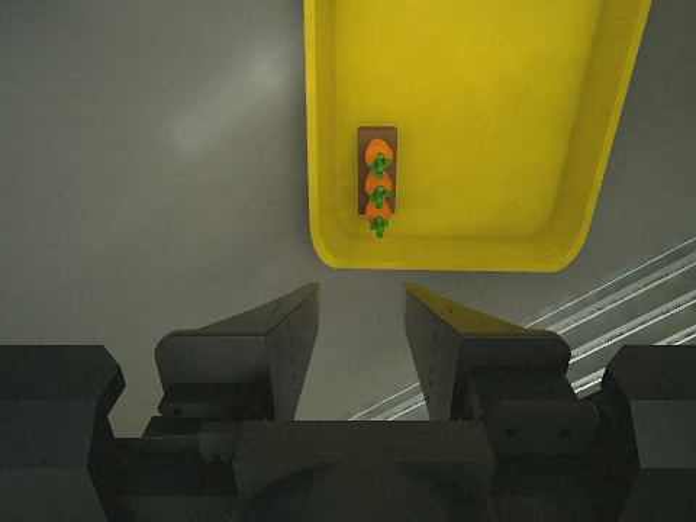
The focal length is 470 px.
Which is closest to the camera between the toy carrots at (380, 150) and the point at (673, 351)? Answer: point at (673, 351)
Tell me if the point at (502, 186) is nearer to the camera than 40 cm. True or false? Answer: true
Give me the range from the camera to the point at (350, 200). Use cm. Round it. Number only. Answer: 28
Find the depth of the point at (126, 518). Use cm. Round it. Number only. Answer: 11
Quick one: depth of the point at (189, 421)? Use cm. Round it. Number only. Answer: 12
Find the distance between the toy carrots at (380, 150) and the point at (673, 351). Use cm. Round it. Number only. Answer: 16
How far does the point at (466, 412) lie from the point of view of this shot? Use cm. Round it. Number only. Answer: 12
